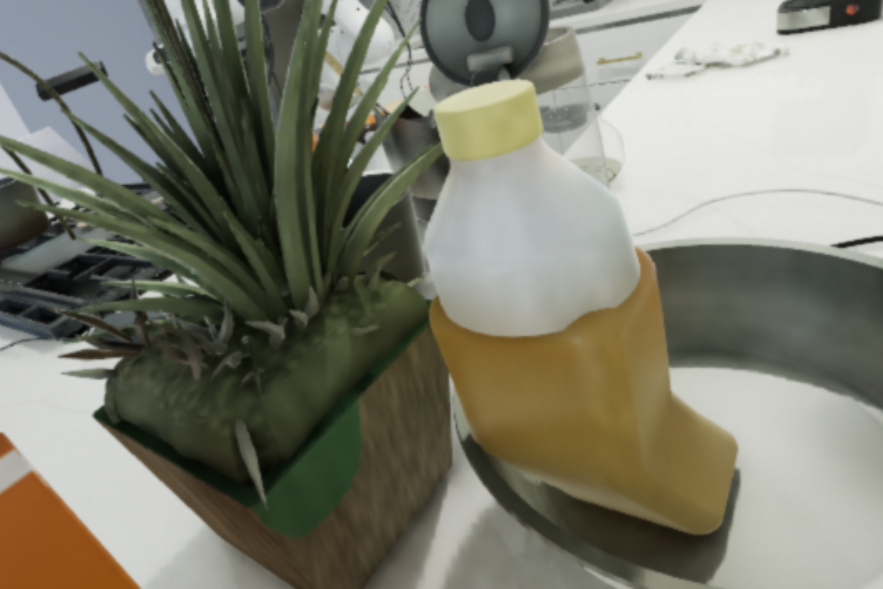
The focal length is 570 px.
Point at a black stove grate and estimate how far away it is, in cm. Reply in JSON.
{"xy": [92, 257], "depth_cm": 102.1}
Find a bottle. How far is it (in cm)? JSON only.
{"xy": [562, 355], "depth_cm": 22.1}
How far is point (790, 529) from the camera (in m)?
0.275
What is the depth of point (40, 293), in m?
0.911
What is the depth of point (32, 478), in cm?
18.8
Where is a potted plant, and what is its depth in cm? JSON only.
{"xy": [351, 375], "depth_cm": 30.7}
